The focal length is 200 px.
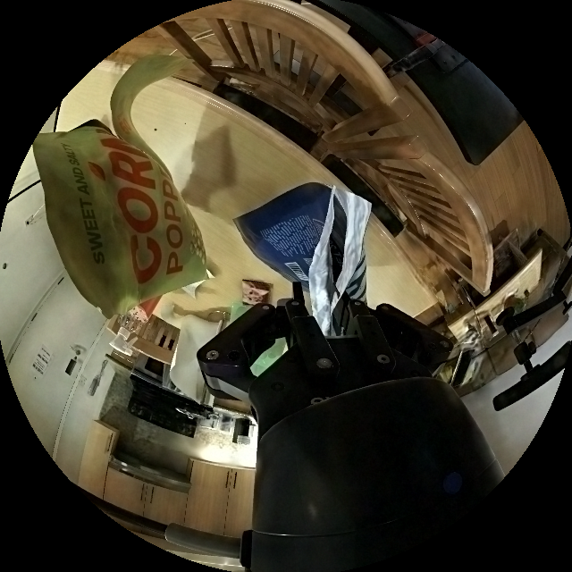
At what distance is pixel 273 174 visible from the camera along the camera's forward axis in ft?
1.06

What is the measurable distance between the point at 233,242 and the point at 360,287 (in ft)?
1.06

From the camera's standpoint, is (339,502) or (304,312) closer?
(339,502)

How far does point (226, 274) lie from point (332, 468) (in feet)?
1.65

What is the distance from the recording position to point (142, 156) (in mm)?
126

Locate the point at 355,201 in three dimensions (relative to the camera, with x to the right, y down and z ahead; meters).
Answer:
(0.043, -0.053, 0.112)

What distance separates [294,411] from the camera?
0.06 meters

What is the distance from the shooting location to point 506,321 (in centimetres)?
18.2

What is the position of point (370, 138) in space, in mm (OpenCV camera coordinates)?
(443, -776, 786)

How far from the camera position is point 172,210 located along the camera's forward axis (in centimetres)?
16.9

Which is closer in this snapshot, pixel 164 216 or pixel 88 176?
pixel 88 176

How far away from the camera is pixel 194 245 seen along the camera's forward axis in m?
0.22

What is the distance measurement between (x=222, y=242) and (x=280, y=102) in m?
0.49

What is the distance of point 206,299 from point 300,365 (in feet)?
1.80

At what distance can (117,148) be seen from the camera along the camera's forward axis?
9.6 cm

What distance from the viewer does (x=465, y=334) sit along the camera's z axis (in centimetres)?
103.3

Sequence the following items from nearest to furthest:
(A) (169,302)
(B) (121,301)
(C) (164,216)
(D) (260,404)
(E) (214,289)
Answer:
1. (D) (260,404)
2. (B) (121,301)
3. (C) (164,216)
4. (E) (214,289)
5. (A) (169,302)
